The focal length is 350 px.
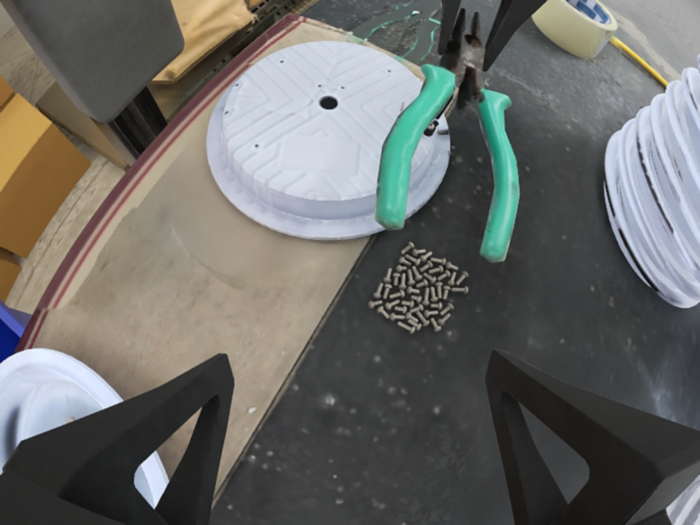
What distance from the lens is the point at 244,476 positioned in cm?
17.5

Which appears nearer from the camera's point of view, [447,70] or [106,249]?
[447,70]

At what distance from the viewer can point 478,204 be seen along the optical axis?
0.771 feet

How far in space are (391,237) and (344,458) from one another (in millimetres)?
139

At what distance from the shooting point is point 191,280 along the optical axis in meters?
0.200

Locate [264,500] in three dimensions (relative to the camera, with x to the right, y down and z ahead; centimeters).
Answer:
(-5.0, 14.1, 17.1)

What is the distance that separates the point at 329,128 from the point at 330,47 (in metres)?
0.081

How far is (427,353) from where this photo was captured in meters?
0.204

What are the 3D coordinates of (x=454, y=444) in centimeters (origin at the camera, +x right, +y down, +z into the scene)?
(6.4, 11.1, 18.9)

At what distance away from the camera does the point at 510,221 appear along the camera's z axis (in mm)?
146

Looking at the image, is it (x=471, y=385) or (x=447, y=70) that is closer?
(x=447, y=70)

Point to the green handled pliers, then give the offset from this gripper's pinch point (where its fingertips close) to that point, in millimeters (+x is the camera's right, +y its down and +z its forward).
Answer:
(492, 105), offset (69, -116, 44)

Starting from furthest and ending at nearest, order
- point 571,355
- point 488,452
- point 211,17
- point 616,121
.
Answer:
point 211,17 > point 616,121 > point 571,355 > point 488,452

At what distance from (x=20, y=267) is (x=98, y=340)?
1.604m

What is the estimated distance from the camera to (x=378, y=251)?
0.220 m

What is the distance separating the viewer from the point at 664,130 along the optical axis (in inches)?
8.17

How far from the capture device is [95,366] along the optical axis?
0.588 ft

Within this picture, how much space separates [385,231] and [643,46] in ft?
1.931
